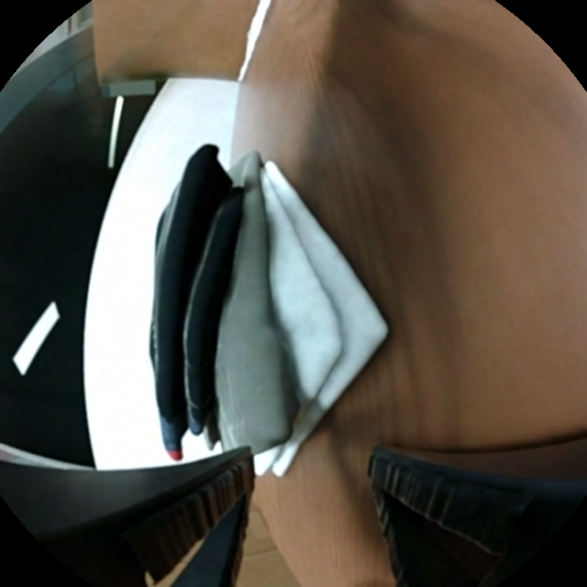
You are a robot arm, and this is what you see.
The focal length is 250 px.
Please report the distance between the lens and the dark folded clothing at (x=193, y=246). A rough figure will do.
Depth: 14 cm.
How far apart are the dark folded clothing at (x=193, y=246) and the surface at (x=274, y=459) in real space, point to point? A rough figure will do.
I'd say 15 cm.
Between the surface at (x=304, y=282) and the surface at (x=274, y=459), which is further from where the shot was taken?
The surface at (x=274, y=459) lies farther out.
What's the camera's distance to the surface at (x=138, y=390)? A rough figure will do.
Maybe 45 cm.
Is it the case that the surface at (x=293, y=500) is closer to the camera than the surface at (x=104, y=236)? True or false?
True
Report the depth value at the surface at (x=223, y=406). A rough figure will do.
Roughly 13 cm.
